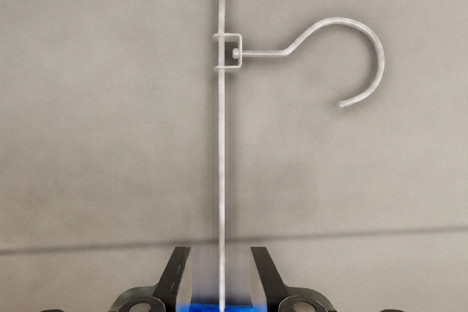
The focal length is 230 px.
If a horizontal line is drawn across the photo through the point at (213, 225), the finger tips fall below it.
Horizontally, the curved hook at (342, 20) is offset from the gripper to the right.
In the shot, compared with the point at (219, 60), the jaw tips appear lower.
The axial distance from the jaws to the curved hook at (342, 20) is 2.0 centimeters.
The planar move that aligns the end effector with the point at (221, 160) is 0.0 centimeters left and 4.6 centimeters up.
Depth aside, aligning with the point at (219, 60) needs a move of 0.1 centimeters left and 9.3 centimeters up.
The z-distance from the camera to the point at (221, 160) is 11.2 centimeters.
